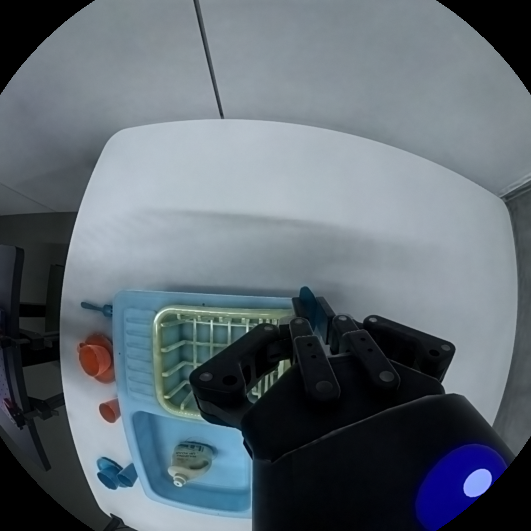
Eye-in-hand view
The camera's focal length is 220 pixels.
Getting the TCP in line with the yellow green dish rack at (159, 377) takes 6.2 inches to the left and 4.2 inches down.
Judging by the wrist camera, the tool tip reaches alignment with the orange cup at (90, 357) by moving down.
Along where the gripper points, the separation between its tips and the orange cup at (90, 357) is 3.6 inches.
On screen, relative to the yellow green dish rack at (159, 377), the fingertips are higher.
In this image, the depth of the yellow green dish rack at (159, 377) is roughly 8.4 inches.
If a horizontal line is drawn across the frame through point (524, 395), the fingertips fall above it.
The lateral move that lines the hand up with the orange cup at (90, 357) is 14.4 inches to the left.
